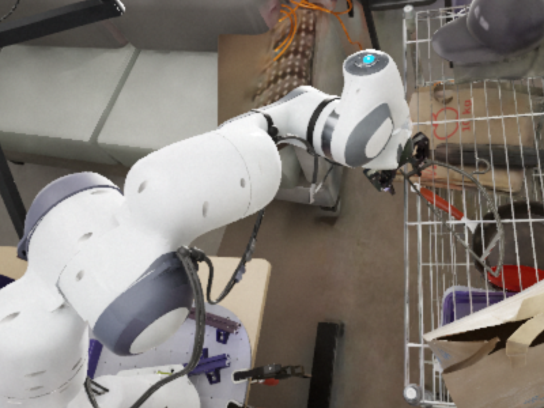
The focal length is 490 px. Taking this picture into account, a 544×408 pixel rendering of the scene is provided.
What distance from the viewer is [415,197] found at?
2.046 metres

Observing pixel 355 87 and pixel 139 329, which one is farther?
pixel 355 87

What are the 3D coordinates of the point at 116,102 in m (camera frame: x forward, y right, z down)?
(2.221, -0.682, -0.454)

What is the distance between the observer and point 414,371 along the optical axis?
5.863 ft

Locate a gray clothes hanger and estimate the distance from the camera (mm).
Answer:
(499, 233), 896 mm

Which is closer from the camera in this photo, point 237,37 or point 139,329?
point 139,329

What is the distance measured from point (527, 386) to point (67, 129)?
6.910 ft

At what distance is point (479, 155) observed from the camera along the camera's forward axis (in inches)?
48.44

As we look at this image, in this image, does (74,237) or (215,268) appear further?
(215,268)

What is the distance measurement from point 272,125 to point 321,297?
1413 mm

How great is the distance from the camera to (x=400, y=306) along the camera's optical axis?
6.215 feet

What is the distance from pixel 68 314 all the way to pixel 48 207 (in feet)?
0.374

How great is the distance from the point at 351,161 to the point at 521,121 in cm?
80.3

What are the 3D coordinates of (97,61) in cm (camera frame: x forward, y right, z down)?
(238.3, -82.4, -68.2)

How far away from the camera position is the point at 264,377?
1.100 metres

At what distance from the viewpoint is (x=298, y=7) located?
6.161ft

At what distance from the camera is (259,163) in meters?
0.563

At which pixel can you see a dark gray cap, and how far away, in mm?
(501, 29), 963 mm

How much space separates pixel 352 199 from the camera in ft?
7.049
